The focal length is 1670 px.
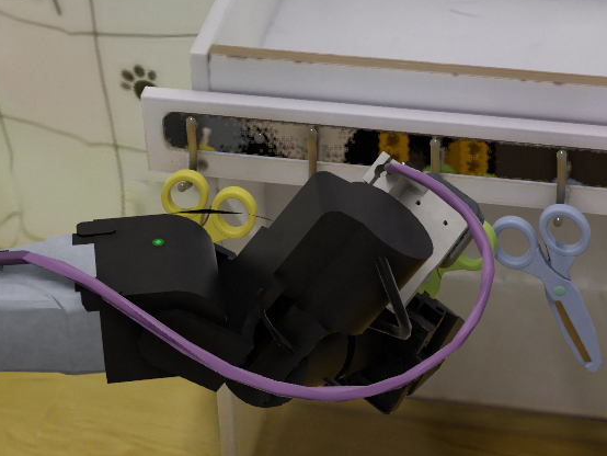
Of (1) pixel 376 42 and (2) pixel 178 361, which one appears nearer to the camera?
(2) pixel 178 361

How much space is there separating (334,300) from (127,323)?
10.7cm

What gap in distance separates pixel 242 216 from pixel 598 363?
275 millimetres

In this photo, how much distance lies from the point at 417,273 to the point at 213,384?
5.87 inches

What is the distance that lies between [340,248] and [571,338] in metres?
0.29

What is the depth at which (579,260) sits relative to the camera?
123.7cm

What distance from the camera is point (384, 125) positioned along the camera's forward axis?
3.416ft

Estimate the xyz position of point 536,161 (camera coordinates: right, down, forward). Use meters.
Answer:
(0.144, -0.041, 1.032)

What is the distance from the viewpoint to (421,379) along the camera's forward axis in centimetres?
100.6

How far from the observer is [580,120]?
102.4 centimetres

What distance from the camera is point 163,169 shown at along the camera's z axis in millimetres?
1097

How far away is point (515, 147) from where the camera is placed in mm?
1029

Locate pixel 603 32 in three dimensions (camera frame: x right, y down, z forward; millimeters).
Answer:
(214, -140, 1196)

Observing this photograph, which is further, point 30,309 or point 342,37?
point 342,37

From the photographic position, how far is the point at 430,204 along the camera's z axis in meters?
0.95

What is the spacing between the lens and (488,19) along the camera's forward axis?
1216 mm

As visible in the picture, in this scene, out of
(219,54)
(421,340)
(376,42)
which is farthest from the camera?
(376,42)
